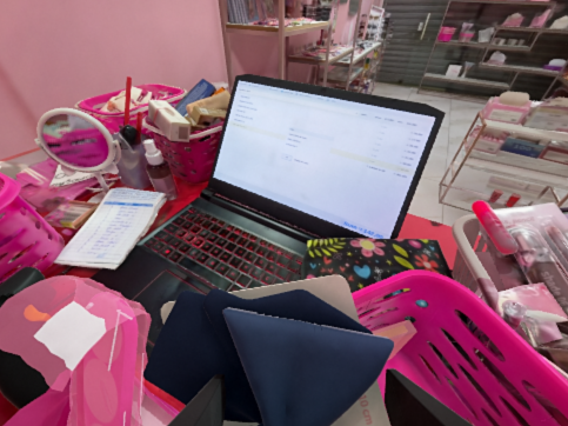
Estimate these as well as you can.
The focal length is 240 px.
Input: Need depth of the pink basket seen at [1, 202] from the camera.
A. 0.286 meters B. 0.151 meters
Output: A
Input: So how far is the white notepad seen at [113, 235] from the pink plastic packaging seen at [42, 324]?
A. 0.699 meters B. 0.319 meters C. 0.066 meters D. 0.145 meters
Output: B
Input: In this picture, how far from the camera is the pink plastic packaging seen at [42, 324]?
A. 0.059 meters B. 0.124 meters C. 0.028 meters
Output: B
